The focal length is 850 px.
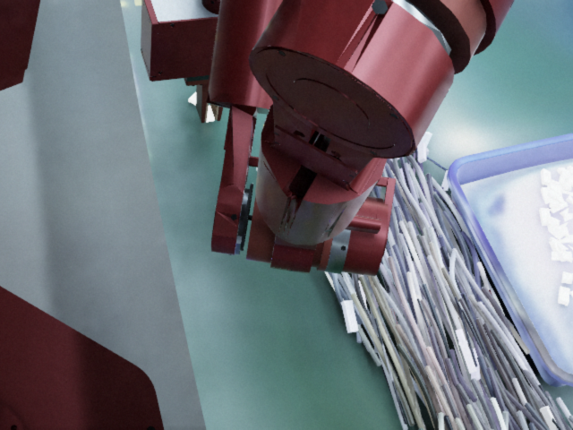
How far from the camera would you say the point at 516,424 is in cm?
74.0

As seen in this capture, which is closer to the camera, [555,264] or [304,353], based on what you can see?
[304,353]

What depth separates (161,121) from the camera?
923 mm

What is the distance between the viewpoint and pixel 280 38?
0.35 metres

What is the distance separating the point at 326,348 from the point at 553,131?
423mm

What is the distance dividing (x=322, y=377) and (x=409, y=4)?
484 millimetres

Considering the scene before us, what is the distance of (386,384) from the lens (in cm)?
77.4

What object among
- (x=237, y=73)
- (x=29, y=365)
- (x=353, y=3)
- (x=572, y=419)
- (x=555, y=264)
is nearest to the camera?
(x=353, y=3)

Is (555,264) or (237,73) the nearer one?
(237,73)

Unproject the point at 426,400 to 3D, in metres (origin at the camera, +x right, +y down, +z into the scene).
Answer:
(0.122, 0.161, 0.737)

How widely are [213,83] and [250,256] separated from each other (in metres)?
0.14

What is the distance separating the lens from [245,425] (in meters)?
0.73

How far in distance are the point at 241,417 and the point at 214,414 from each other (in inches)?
0.92

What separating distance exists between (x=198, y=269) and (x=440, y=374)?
247 millimetres

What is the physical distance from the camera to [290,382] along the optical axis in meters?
0.76

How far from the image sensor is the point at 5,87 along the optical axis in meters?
0.59

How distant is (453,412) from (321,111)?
0.42 m

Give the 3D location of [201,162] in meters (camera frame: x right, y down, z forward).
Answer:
(-0.089, -0.055, 0.897)

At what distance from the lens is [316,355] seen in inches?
30.76

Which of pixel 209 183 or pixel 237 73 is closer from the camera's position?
pixel 237 73

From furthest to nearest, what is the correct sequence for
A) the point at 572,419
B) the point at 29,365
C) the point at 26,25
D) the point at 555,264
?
the point at 29,365 > the point at 555,264 > the point at 572,419 > the point at 26,25

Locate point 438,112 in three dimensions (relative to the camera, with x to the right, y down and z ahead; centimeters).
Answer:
(17.8, -12.0, 99.8)

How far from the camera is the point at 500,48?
108.6cm
